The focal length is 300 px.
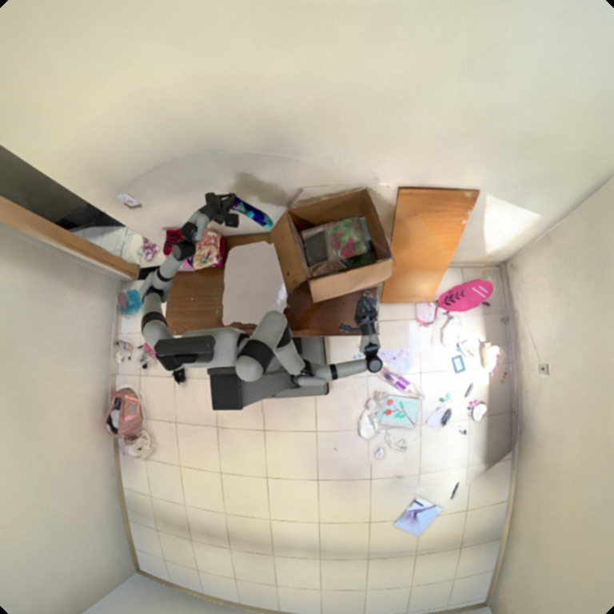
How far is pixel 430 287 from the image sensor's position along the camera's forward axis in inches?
72.61

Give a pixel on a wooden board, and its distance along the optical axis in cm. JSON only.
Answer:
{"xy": [423, 227], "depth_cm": 131.0}

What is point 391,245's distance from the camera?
146.2 centimetres

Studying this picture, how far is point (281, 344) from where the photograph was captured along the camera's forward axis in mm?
940

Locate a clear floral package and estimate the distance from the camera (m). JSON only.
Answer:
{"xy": [340, 240], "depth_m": 1.260}

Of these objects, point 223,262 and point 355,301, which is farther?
point 223,262

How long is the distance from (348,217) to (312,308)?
1.573 feet

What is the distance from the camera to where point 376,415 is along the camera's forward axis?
1952 millimetres

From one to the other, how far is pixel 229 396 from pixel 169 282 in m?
0.47

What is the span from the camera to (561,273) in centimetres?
122.9

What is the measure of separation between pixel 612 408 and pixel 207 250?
2.21 metres

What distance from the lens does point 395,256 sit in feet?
5.09

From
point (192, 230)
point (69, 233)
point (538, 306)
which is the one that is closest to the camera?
point (192, 230)

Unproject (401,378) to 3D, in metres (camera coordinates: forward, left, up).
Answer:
(1.926, -0.653, -0.494)

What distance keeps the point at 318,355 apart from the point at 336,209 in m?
1.02

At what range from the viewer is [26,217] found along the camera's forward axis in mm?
1230

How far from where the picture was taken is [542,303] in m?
1.45

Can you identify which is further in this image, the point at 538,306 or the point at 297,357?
the point at 538,306

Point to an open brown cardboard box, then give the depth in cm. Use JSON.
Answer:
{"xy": [319, 288], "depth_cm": 111.8}

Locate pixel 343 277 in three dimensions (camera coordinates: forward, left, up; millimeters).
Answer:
(1088, -135, 111)
